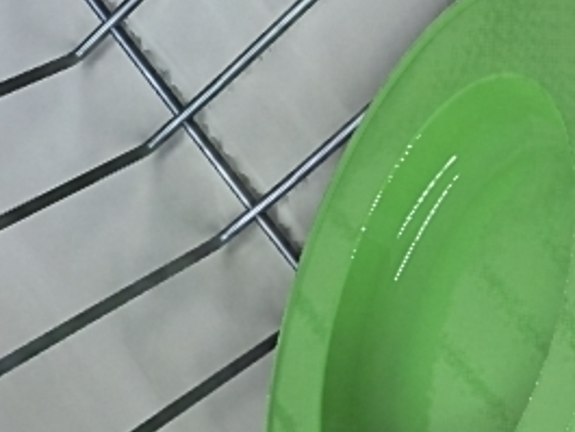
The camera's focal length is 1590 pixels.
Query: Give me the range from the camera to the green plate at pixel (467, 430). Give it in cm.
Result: About 28.4cm.
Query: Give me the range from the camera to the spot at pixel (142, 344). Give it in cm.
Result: About 38.8cm.
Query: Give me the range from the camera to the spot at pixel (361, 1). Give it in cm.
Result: About 33.2cm.
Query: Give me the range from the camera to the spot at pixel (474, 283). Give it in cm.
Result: About 29.9cm.
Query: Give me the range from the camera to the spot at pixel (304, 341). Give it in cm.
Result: About 32.9cm.
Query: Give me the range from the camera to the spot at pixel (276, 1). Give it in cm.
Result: About 34.1cm.
